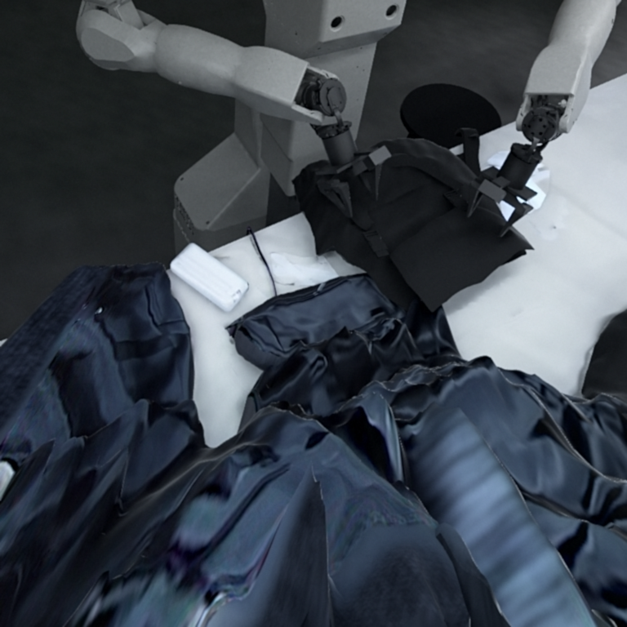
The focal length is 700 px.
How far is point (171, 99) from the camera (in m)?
2.774
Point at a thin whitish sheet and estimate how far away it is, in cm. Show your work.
Position in the image: (290, 271)
Edge pixels: (272, 269), (332, 269)
Size in the image = 332 − 272 = 60 px
True size ≈ 12.1 cm
Depth = focal length × true size ÷ size in the image = 700 × 12.1 ÷ 60 = 141.2 cm
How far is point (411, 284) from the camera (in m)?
1.295
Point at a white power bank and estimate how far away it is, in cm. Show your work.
Position in the image: (220, 289)
Edge pixels: (179, 254), (240, 299)
Size in the image = √((240 − 179)² + (299 − 254)²) = 76 px
True size ≈ 15.3 cm
Depth = focal length × true size ÷ size in the image = 700 × 15.3 ÷ 76 = 140.9 cm
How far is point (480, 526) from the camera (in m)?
0.831
